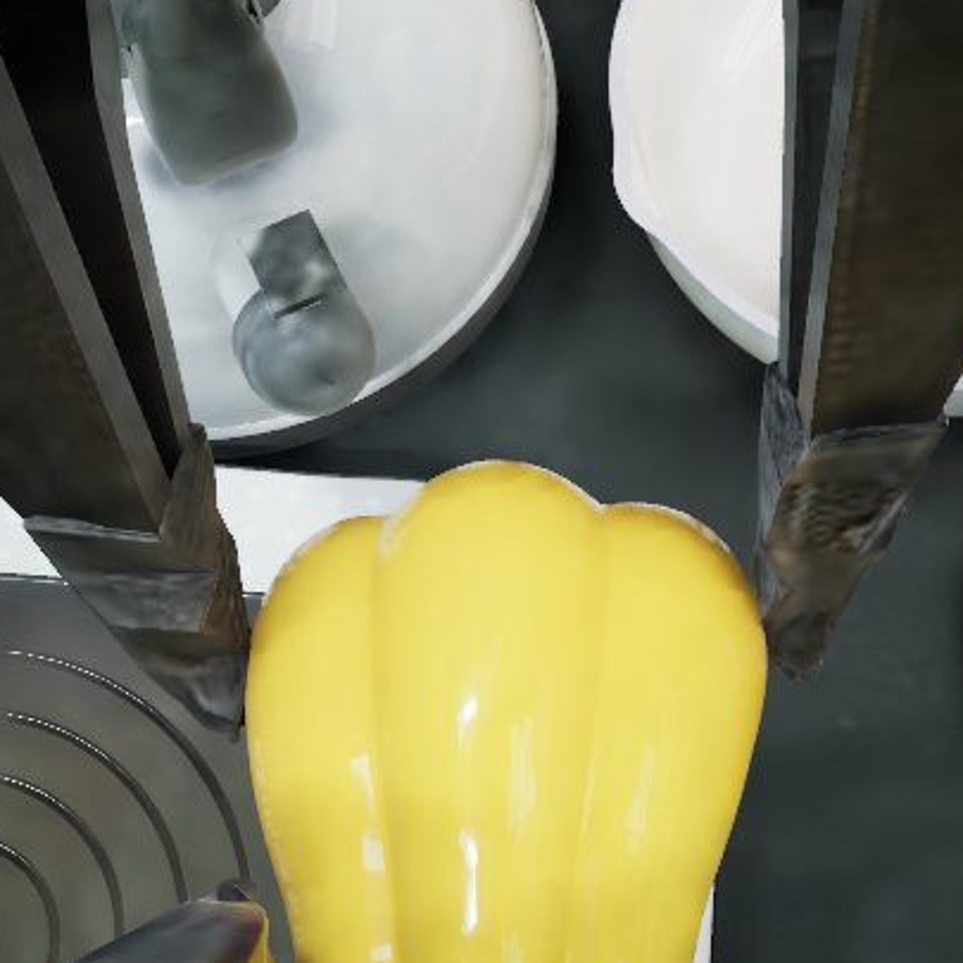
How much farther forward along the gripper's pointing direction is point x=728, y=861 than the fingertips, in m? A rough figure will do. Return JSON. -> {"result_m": 0.12}
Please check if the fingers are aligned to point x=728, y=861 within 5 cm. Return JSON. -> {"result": false}
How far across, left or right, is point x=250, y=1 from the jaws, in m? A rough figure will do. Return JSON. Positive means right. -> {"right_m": -0.05}
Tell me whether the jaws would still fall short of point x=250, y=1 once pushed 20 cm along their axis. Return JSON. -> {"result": false}
